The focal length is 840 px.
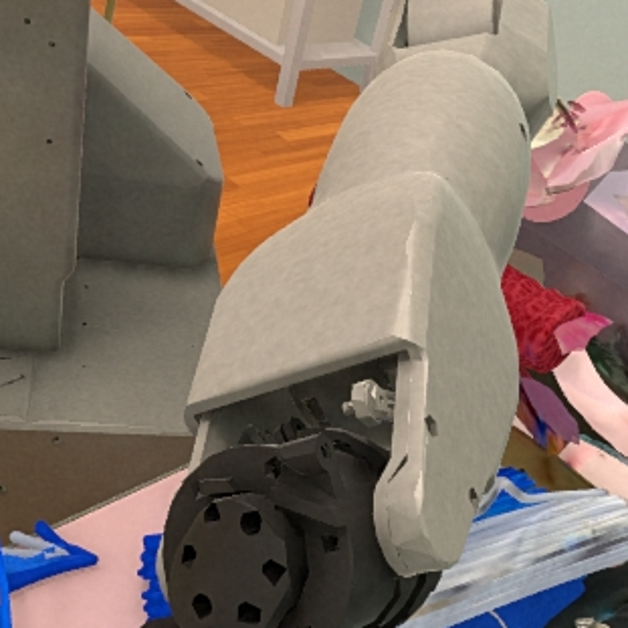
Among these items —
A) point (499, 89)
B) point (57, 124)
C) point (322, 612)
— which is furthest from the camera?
point (57, 124)

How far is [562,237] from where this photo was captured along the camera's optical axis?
1.018 metres

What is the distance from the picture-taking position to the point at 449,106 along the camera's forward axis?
0.396 metres

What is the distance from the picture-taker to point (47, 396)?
2.503ft

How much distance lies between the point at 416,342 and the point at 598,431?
719 mm

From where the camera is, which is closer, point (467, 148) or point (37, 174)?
point (467, 148)

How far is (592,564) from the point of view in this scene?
20.33 inches

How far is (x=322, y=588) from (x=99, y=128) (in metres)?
0.758

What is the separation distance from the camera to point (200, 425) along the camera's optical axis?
0.286m

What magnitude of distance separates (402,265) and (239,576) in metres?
0.112

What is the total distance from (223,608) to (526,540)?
336 mm

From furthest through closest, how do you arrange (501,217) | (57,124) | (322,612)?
(57,124)
(501,217)
(322,612)

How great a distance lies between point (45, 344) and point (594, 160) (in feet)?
1.841

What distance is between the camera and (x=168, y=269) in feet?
3.192

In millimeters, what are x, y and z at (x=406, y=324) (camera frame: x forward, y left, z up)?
(251, -28, -3)

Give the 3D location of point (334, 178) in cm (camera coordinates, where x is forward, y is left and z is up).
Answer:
(37.6, -0.9, 5.9)

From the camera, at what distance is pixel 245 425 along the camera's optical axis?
302 millimetres

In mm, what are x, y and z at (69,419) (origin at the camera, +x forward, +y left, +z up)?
(744, 212, -93)

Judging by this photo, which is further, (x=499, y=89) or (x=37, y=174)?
(x=37, y=174)

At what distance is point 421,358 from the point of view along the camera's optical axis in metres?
0.247

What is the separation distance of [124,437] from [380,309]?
21.04 inches

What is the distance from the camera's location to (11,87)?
0.670m

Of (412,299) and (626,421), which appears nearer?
(412,299)
